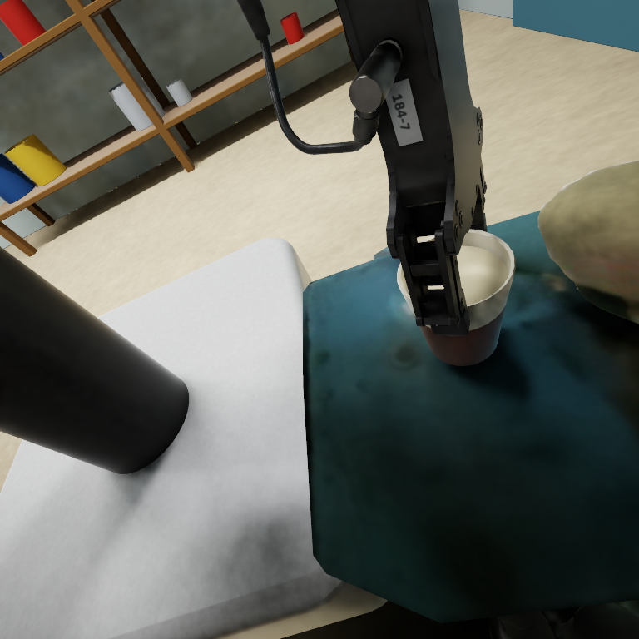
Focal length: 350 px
> Check whether the distance from the camera to the point at (631, 479) exceeds 4 inches. Answer yes or no.
yes
> distance from camera to the point at (491, 333)?
8.1 inches
> Quick one: depth of the point at (435, 46)?
4.0 inches
> Pick the nearer of the point at (418, 598) and the point at (572, 9).
the point at (418, 598)
> How far is the point at (491, 333) away from the point at (435, 46)?
6.0 inches
> From the camera's point of view, how much farther is the point at (234, 517) than the point at (373, 115)?
8.8 inches
> Tell me how far it is between the point at (572, 9) and the point at (234, 517).
63.9 inches
